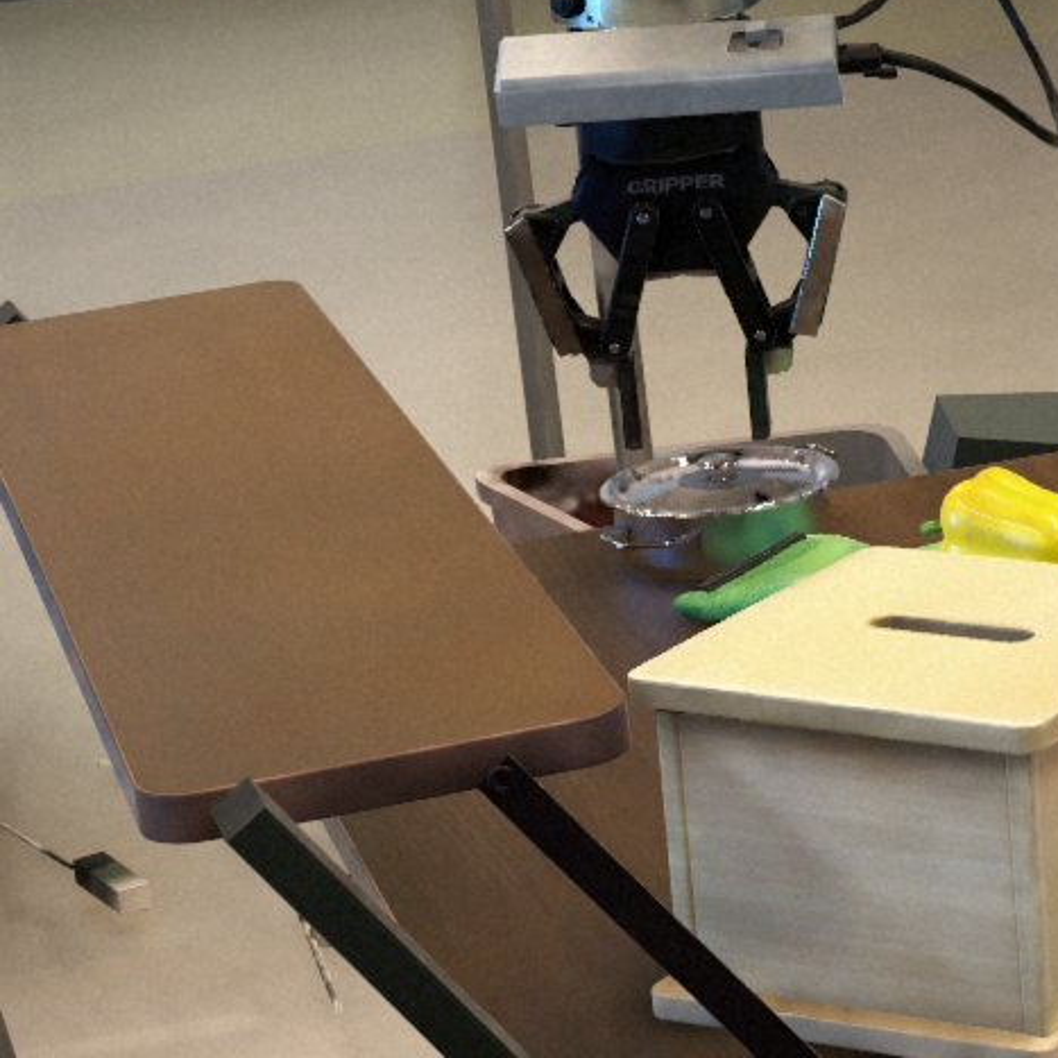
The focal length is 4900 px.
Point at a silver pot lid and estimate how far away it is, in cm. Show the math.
Location: (696, 485)
Opposite edges: (609, 480), (835, 480)
Span in pixels = 835 - 609 = 226 px
Physical span ≈ 9.9 cm
Distance from the camera = focal length * physical span / span in pixels = 4900 * 9.9 / 226 = 214.6 cm
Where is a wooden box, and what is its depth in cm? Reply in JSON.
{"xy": [877, 843], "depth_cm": 149.7}
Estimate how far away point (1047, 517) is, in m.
1.898
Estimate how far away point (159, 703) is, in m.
1.501
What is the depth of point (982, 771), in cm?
146.7
